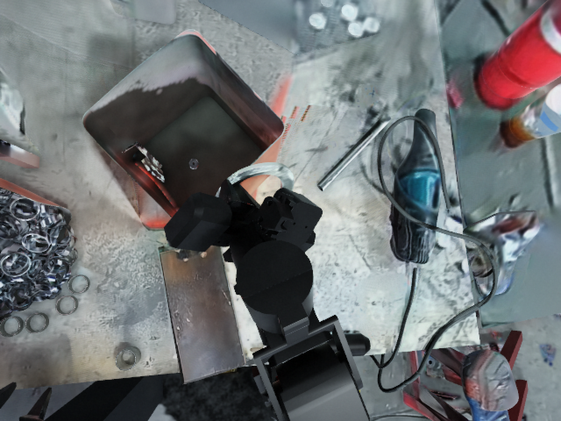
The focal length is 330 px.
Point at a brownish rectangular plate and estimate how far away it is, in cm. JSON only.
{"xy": [193, 315], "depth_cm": 65.5}
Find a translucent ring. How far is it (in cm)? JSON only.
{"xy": [266, 167], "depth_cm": 42.3}
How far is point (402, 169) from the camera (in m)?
0.742
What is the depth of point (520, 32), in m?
0.731
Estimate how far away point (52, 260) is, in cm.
66.3
